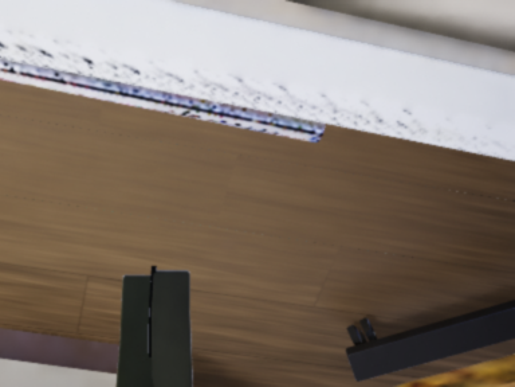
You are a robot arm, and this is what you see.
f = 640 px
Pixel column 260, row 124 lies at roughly 21 centimeters from the camera.
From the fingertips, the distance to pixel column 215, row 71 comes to 5 centimeters.
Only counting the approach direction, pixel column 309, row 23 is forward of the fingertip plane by 4 centimeters.
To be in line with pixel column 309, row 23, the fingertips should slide 3 centimeters to the right.
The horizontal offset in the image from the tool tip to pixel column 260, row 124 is 3 centimeters to the right.
